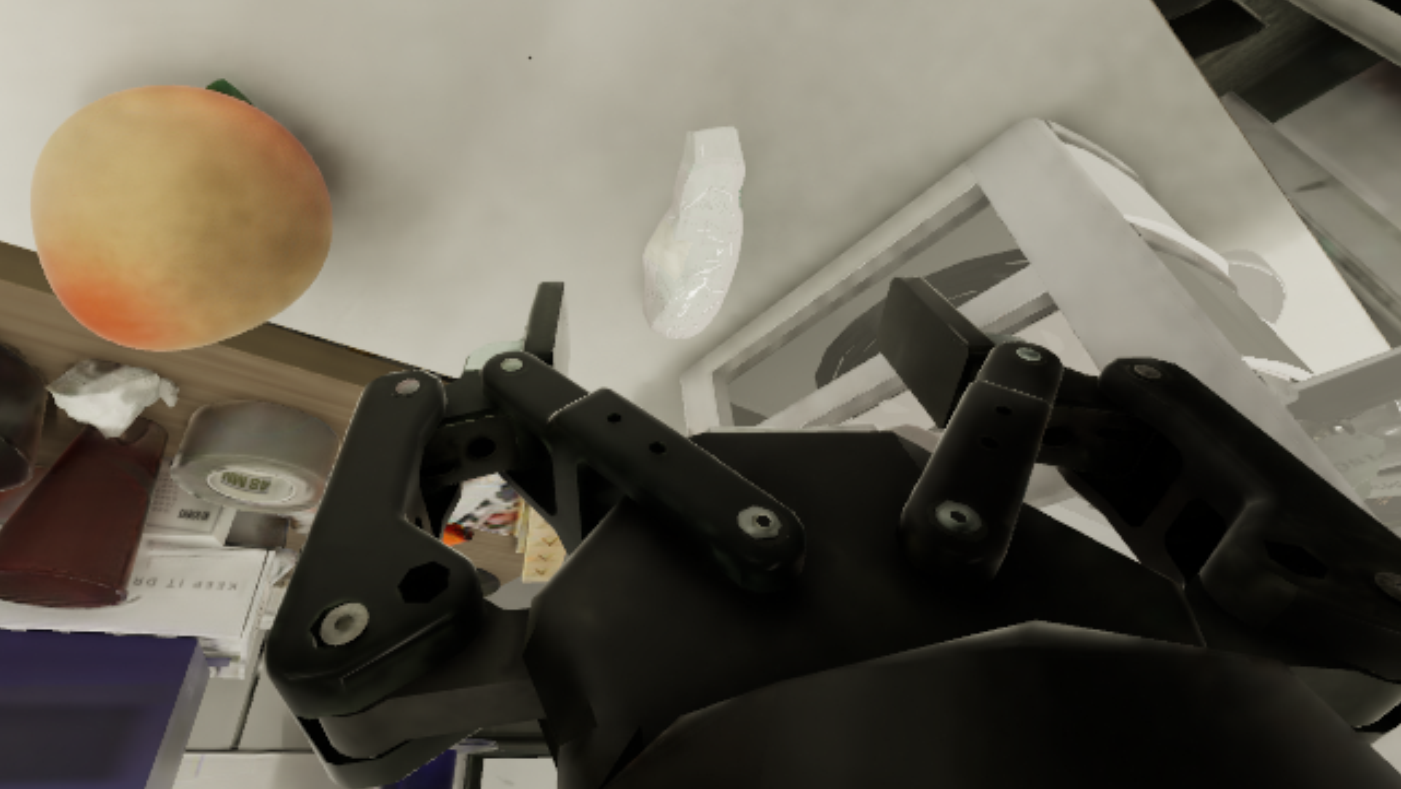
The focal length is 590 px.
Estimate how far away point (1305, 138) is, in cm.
96.1
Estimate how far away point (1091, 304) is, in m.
0.171
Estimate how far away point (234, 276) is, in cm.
16.6
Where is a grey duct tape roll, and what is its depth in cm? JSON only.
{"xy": [293, 477], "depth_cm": 47.2}
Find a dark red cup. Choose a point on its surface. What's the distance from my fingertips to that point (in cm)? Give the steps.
Where the fingertips would meet: pixel (720, 287), depth ~ 16.9 cm
Dark red cup: pixel (75, 525), depth ~ 40.6 cm
Ahead = object depth - fingertip depth = 40.6 - 16.9 = 23.7 cm
Right of the fingertips ~ -40.5 cm
Down from the fingertips ~ 13.7 cm
Distance = sqrt(ahead**2 + right**2 + down**2) = sqrt(23.7**2 + (-40.5)**2 + 13.7**2) = 48.9 cm
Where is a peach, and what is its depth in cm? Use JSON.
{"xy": [165, 243], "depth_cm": 15.3}
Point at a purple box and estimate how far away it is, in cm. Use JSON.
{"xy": [114, 731], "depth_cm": 43.2}
